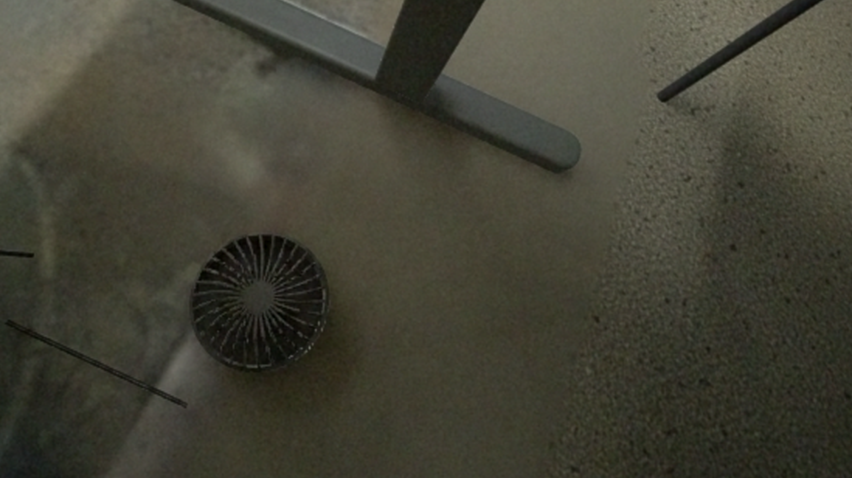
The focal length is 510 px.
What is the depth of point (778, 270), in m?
0.789
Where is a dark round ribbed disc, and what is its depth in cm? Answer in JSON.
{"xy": [245, 309], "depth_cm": 56.3}
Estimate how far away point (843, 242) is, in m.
0.831
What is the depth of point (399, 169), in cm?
72.7
